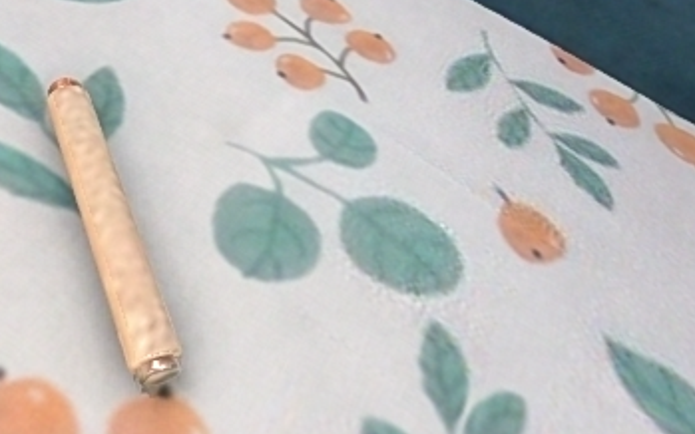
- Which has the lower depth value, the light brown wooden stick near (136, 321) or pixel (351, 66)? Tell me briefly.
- Looks like the light brown wooden stick near (136, 321).
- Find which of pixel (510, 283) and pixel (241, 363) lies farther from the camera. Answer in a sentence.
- Pixel (510, 283) is further away.
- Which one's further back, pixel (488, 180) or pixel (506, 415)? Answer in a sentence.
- The farther one is pixel (488, 180).
